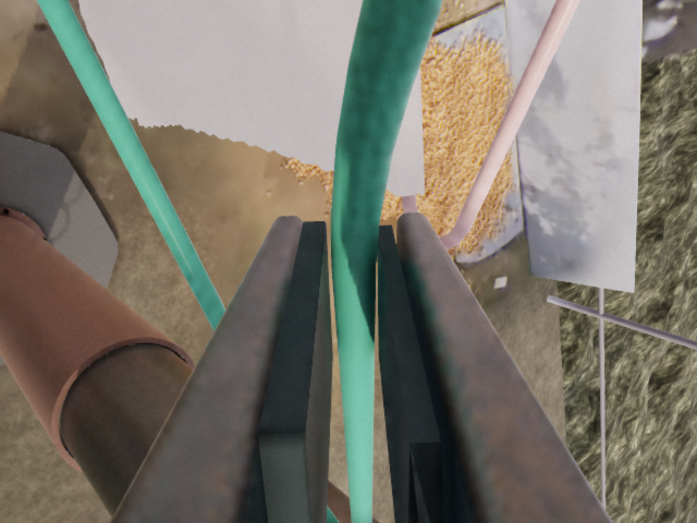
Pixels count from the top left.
- straight-line distance the pink plastic hanger at (540,62) to pixel (33,384) (centimetres): 70.5
- depth at pixel (33,384) (centimetres): 67.7
- depth at the pink plastic hanger at (540,62) (centimetres): 15.5
- pixel (295,64) to pixel (291,17) straight line (centimetres): 1.8
- pixel (295,64) depth from viewpoint (centimetres): 22.9
- distance from camera to pixel (63,432) (centimetres): 62.3
- farther of pixel (0,300) and pixel (291,17): pixel (0,300)
- Euclidean pixel (366,130)–pixel (0,300) (centimetres): 95.8
